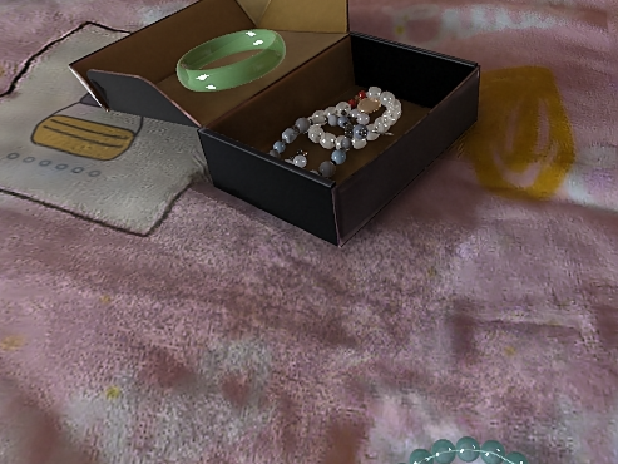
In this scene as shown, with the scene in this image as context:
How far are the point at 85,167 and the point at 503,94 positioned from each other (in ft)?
0.93

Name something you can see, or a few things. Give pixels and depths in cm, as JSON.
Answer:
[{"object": "green jade bangle", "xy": [230, 80], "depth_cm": 41.2}, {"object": "white bead bracelet", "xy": [382, 124], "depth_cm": 40.9}]

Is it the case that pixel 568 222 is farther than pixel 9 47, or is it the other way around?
pixel 9 47

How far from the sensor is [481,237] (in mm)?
369

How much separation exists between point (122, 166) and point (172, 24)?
5.43 inches

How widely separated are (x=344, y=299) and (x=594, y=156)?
0.642 feet

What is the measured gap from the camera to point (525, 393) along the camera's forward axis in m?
0.30

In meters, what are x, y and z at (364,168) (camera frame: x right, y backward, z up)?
(0.030, -0.333, 0.033)

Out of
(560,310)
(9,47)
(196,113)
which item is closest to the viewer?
(560,310)

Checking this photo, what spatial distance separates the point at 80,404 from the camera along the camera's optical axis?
0.30 meters

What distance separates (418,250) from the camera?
0.36 metres

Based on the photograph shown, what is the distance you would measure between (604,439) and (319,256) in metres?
0.17

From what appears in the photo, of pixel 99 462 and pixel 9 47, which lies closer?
pixel 99 462

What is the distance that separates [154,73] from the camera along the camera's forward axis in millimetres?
467

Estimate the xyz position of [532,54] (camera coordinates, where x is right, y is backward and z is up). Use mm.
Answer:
(168, -468, 133)

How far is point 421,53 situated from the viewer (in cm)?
41.8

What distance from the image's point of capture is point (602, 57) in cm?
47.0

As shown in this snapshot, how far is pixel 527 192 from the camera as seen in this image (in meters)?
0.40
